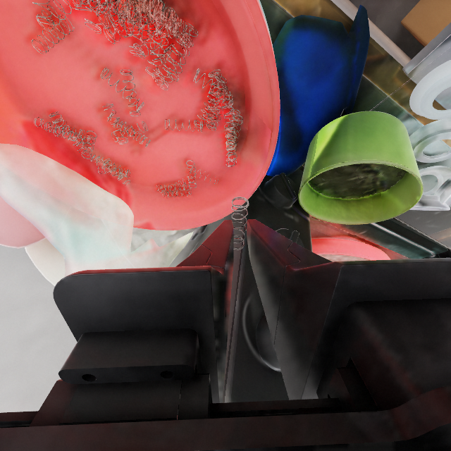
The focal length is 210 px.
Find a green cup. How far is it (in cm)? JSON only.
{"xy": [377, 134], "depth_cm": 18.6}
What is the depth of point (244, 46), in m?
0.122
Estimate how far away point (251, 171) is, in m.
0.173
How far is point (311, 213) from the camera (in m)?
0.260
